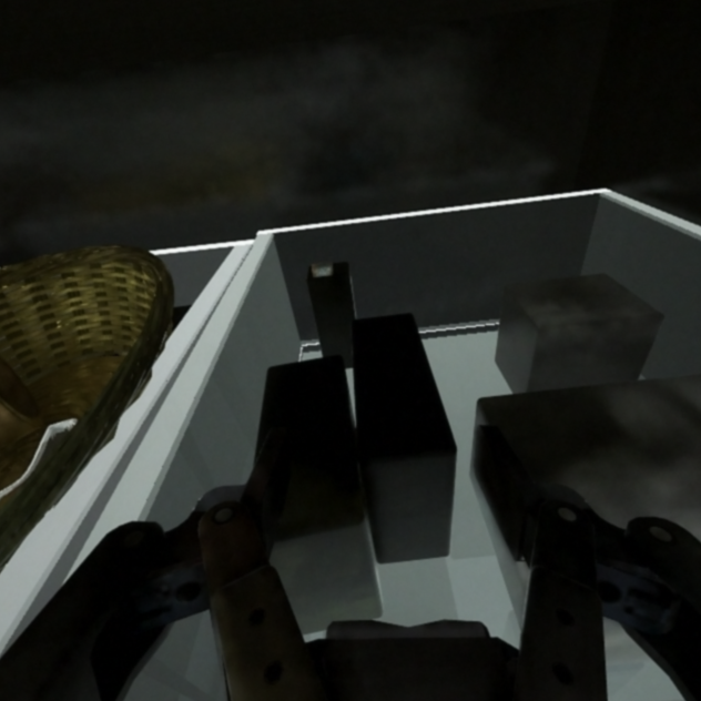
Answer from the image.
How far is the fingertip position from the spot at column 110, row 297? Answer: The gap from the gripper tips to the spot at column 110, row 297 is around 201 millimetres.
How far should you strafe to line up with the spot at column 18, row 424? Answer: With respect to the gripper tips, the lateral displacement of the spot at column 18, row 424 is 165 millimetres to the left.
Is the gripper lined up with the spot at column 379, row 538 to within 38 millimetres? Reply YES or NO. Answer: NO
Let me know the depth of the spot at column 379, row 538. Answer: The distance between the lens and the spot at column 379, row 538 is 172 millimetres.
How far away does the spot at column 18, row 424 sit from the point where this was shot? Answer: The range from the camera to the spot at column 18, row 424 is 162 millimetres.
